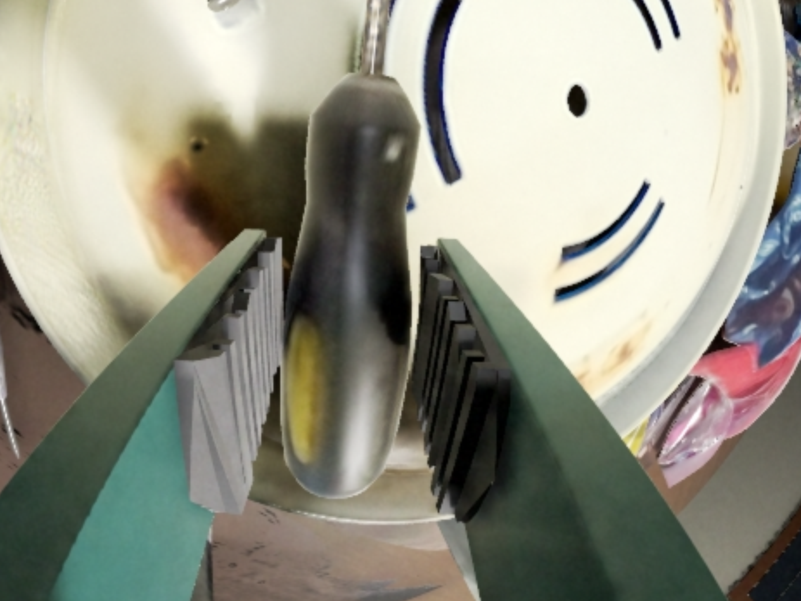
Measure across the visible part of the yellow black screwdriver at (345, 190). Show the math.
Real size ≈ 1.8 cm
Opposite edges: (306, 188), (409, 195)
Size in pixels = √((409 - 306)² + (195 - 188)²) = 103 px
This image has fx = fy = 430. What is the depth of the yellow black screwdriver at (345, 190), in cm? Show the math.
Distance from the camera = focal length × real size / size in pixels = 430 × 1.8 / 103 = 7.5 cm
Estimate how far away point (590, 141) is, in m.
0.110
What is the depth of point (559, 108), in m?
0.102
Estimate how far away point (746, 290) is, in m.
0.184
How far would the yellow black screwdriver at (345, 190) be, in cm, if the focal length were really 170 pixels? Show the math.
Distance from the camera = focal length × real size / size in pixels = 170 × 1.8 / 103 = 3.0 cm
